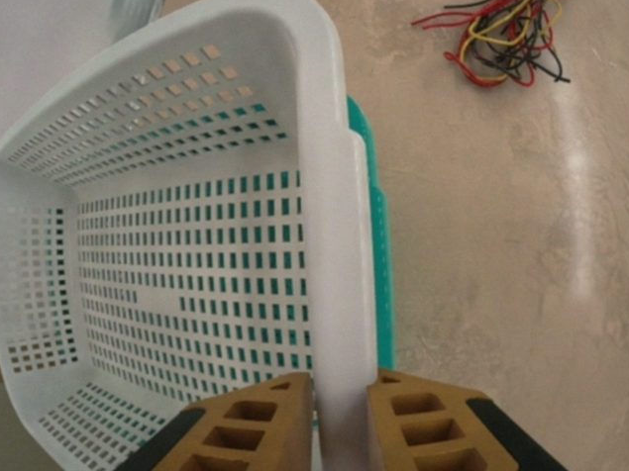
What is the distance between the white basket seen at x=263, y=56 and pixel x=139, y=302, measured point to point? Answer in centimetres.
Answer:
21.5
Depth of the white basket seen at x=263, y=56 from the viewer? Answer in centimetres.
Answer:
10.5
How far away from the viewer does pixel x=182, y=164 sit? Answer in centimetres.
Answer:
20.5
